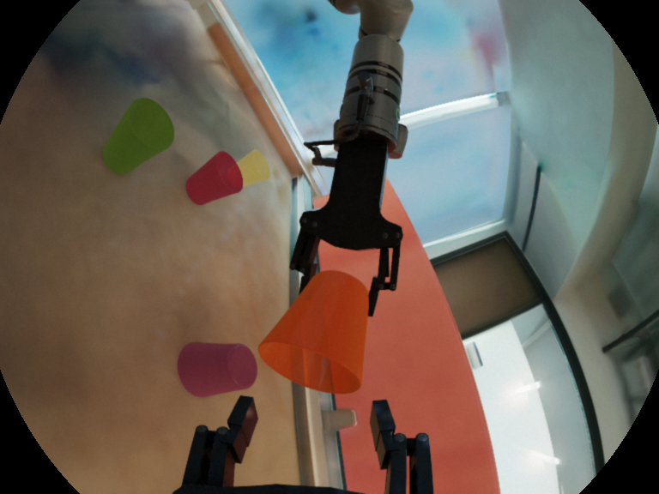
Q: need width of the orange red cup at pixel (x=307, y=328)
No need to be exact. Tell me briefly.
A: The orange red cup at pixel (x=307, y=328): about 6 cm.
Q: how far the orange red cup at pixel (x=307, y=328) from the purple cup at pixel (x=234, y=373)
No need to be exact. Tell me briefly.
A: Best guess: 15 cm.
Q: What depth would a depth sensor at the camera report for the orange red cup at pixel (x=307, y=328)? No need to be exact. Tell me briefly.
A: The orange red cup at pixel (x=307, y=328) sits about 14 cm away.
Q: Is the crimson cup at pixel (x=216, y=170) or is the purple cup at pixel (x=234, y=373) the farther one from the camera? Tell me briefly.
A: The crimson cup sits farther back.
